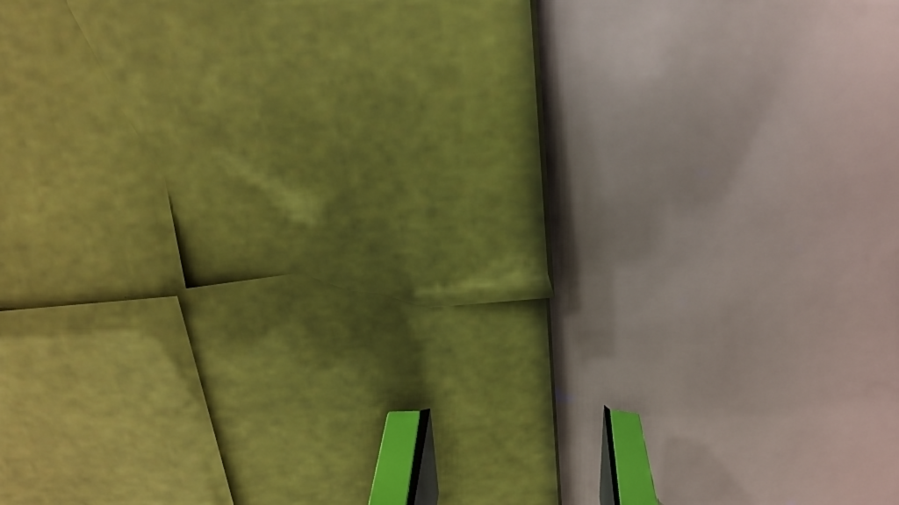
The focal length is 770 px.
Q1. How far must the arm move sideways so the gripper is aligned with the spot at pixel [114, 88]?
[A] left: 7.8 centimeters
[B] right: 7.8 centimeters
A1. A

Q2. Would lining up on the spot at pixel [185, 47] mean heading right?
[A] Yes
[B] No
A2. B

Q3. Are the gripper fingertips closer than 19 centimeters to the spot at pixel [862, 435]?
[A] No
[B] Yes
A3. B

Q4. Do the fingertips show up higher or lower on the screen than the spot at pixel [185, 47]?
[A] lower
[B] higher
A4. A

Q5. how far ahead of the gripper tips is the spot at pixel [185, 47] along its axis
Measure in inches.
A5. 0.4 inches.

